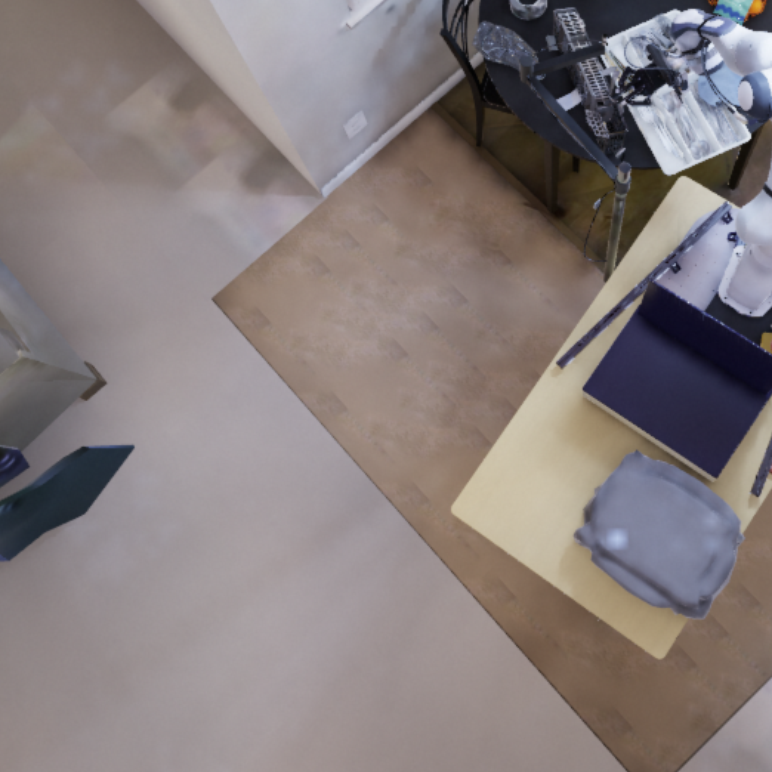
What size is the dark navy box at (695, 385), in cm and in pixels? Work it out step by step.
Physical size ≈ 42.0 cm
Opposite edges: (618, 334), (752, 422)
Size in pixels = √((752 - 618)² + (422 - 334)²) = 160 px
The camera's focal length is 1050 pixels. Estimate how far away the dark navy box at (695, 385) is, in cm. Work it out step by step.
Distance from the camera = focal length · physical size / size in pixels = 1050 · 42.0 / 160 = 275.6 cm
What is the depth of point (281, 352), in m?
3.957
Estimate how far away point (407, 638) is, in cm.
364.7
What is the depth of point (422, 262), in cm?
400.1
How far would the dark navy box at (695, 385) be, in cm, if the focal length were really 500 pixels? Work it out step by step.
Distance from the camera = focal length · physical size / size in pixels = 500 · 42.0 / 160 = 131.2 cm
